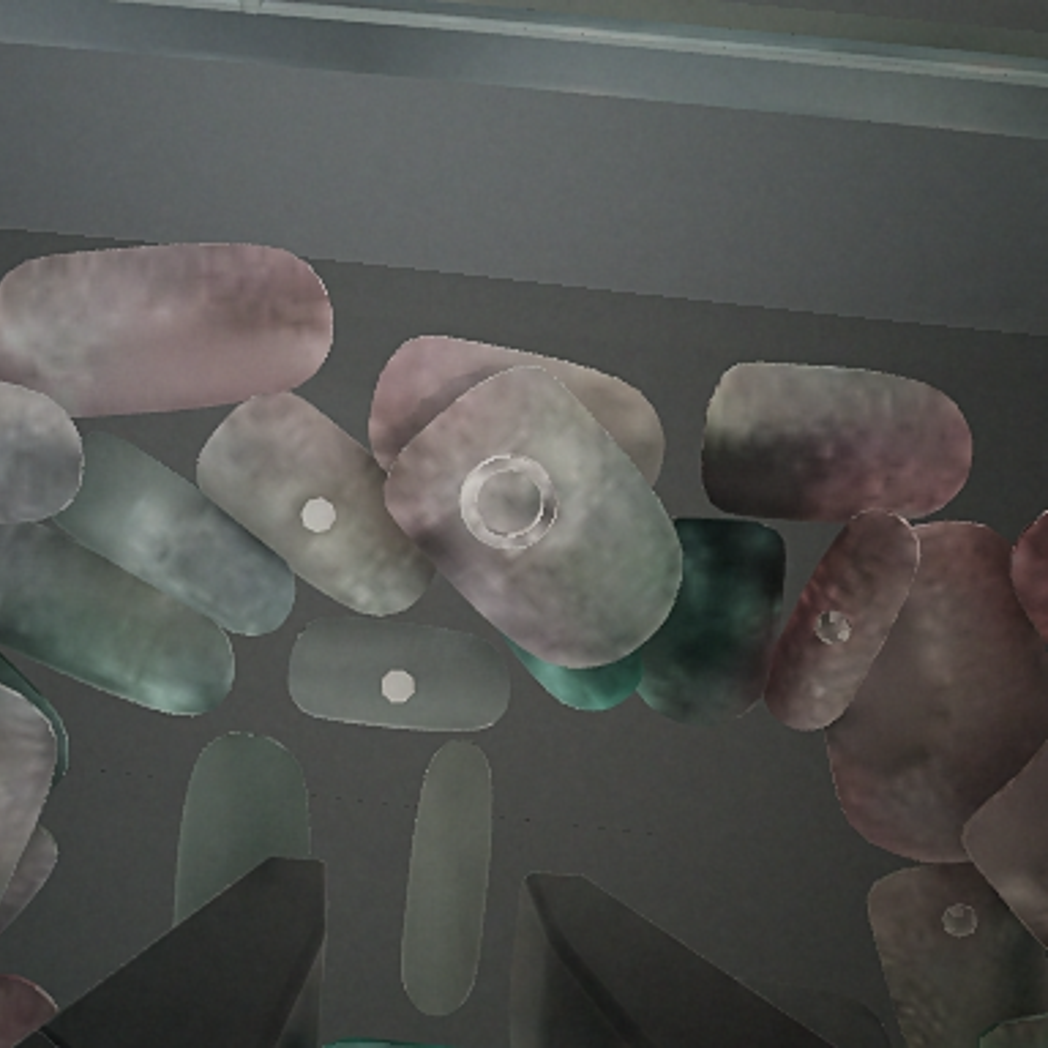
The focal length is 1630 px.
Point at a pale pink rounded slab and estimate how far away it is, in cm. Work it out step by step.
Location: (225, 345)
Opposite edges: (152, 246), (164, 412)
Span in pixels = sqrt((164 - 152)^2 + (412 - 246)^2) = 166 px
True span: about 1.2 cm
Distance = focal length * true span / span in pixels = 1630 * 1.2 / 166 = 11.8 cm
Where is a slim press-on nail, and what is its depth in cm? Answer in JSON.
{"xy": [451, 929], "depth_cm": 12.1}
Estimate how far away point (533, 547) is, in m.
0.11
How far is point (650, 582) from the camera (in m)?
0.11
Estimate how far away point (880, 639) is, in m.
0.11
